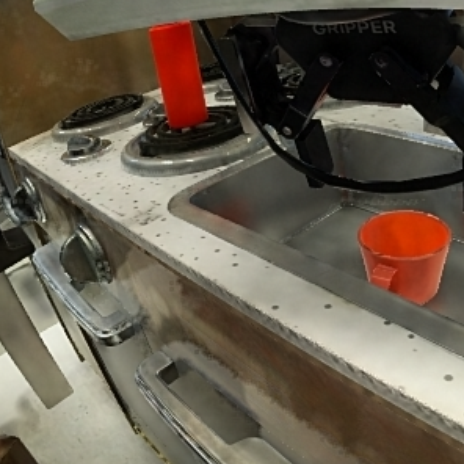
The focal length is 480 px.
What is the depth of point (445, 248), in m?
0.27
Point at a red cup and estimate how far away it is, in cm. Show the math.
Position in the image: (395, 267)
Opposite edges: (357, 241), (443, 264)
Size in pixels = √((443 − 357)² + (264 − 241)²) = 89 px
Physical size ≈ 5.4 cm
Depth = focal length × physical size / size in pixels = 480 × 5.4 / 89 = 29.1 cm
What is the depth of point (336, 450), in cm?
21.5
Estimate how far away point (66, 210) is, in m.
0.39
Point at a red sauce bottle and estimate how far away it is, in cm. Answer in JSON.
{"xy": [177, 87], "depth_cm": 36.4}
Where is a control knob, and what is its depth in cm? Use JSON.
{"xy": [83, 254], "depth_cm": 36.7}
